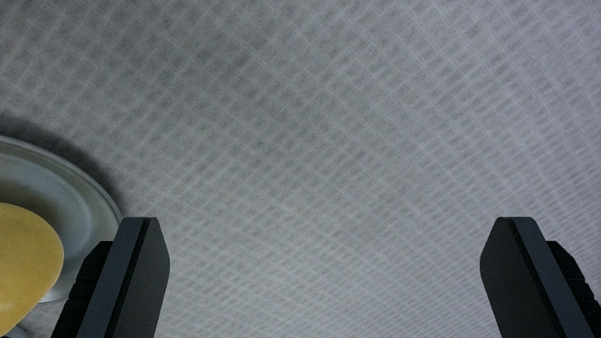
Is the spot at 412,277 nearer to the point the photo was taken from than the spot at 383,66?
no
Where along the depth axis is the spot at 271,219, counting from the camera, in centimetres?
It's roughly 30.5 cm from the lens.
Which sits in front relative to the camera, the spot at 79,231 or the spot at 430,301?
It's the spot at 79,231.
